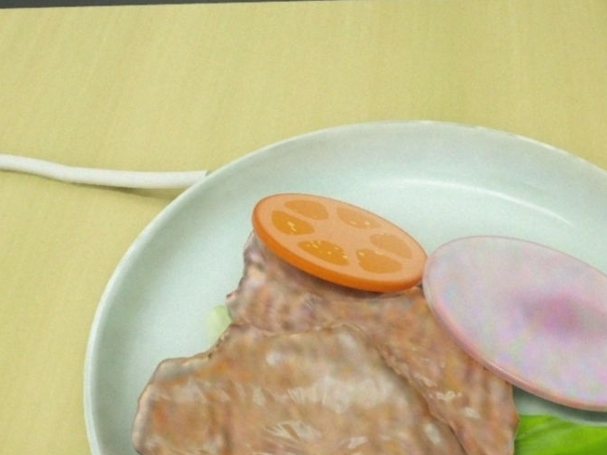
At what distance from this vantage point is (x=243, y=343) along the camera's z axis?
263mm

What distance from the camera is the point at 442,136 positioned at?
335 mm

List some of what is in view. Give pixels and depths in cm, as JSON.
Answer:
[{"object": "tomato slice", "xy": [373, 262], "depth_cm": 29.0}, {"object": "onion slice", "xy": [502, 301], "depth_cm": 28.2}]

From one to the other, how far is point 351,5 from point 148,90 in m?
0.123

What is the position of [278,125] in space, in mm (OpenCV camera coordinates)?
(-12, -48, 383)

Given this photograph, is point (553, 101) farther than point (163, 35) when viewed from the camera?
No

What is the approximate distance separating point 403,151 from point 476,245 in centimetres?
5.7

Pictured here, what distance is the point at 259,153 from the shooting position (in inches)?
12.98

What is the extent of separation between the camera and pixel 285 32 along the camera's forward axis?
17.09 inches

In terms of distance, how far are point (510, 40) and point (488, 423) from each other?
22.9 cm

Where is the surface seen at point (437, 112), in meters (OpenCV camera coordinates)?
(0.062, -0.054, 0.381)

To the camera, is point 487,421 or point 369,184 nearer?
point 487,421

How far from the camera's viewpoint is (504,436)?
247 mm

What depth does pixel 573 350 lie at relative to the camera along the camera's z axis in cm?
26.9

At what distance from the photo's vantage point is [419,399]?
0.239 meters

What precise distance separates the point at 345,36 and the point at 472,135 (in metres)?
0.124

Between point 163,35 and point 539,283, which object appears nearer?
point 539,283

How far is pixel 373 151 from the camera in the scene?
13.45 inches
